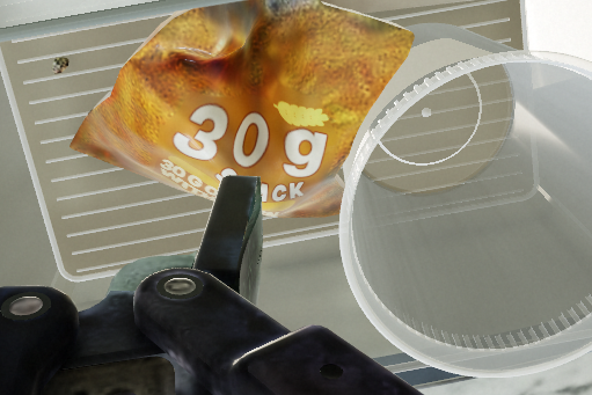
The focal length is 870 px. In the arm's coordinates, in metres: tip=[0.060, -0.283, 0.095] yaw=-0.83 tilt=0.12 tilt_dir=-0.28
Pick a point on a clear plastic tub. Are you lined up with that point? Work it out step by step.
Clear plastic tub: pixel (560, 173)
Where the gripper would land: (363, 37)
Offset right in the image ~ 0.090 m
Offset up in the image ~ -0.060 m
Image right, in the arm's axes = (cos(yaw), sin(yaw)) = (cos(-0.83), sin(-0.83)) = (0.675, -0.738)
Image up, in the arm's axes = (-sin(yaw), cos(yaw)) = (0.738, 0.675)
Move = offset right * image right + offset up * image up = 0.090 * (0.675, -0.738) + (-0.060) * (0.738, 0.675) = (0.016, -0.107) m
Goal = tip + move = (0.060, -0.283) + (0.016, -0.107) = (0.076, -0.390) m
Length of the move = sqrt(0.016**2 + (-0.107)**2) = 0.108 m
Lined up (within 0.02 m)? 0.108 >= 0.02, so no
